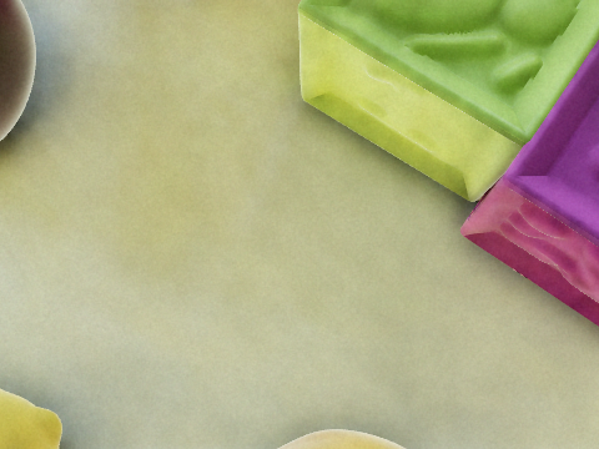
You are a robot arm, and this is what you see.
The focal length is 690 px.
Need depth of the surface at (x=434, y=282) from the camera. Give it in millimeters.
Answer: 184 mm.
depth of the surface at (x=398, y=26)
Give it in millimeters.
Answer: 144 mm.
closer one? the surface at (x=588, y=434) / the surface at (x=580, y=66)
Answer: The surface at (x=580, y=66).
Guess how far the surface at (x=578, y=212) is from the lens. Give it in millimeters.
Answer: 130 mm.
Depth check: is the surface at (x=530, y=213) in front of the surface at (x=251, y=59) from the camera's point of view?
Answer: Yes.
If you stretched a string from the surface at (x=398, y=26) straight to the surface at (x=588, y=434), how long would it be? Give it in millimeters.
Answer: 113 mm.
